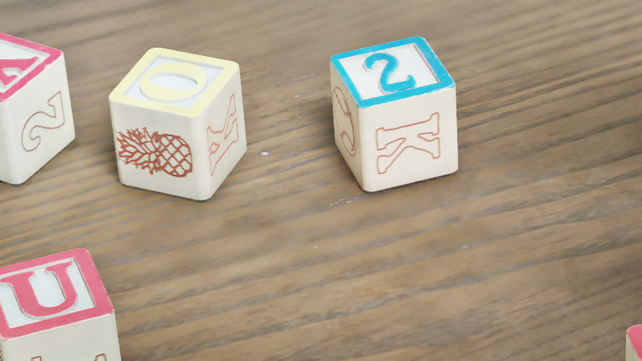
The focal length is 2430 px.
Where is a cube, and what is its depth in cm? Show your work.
Location: (151, 110)
Edge pixels: (164, 192), (190, 53)
Size in the image = √((190 - 164)² + (192 - 53)²) = 141 px
Actual size ≈ 4.2 cm
Distance = focal length · actual size / size in the image = 2430 · 4.2 / 141 = 72.4 cm
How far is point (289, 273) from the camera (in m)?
0.67
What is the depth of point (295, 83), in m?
0.75
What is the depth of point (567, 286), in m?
0.66
